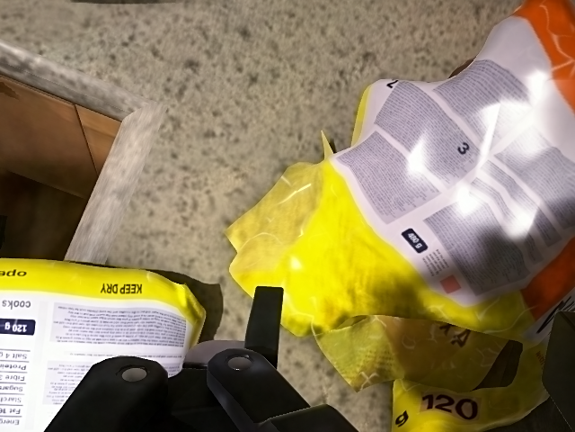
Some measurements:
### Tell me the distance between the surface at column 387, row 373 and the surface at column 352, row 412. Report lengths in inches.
1.3 in

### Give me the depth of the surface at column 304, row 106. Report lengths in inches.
15.2 in

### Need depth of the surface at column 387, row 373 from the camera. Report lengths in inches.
14.8 in

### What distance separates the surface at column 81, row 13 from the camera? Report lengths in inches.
14.3 in

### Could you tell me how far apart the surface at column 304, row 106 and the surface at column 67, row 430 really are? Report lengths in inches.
12.4 in

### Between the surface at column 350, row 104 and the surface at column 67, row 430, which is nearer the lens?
the surface at column 67, row 430

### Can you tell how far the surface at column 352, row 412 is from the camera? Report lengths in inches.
14.6 in

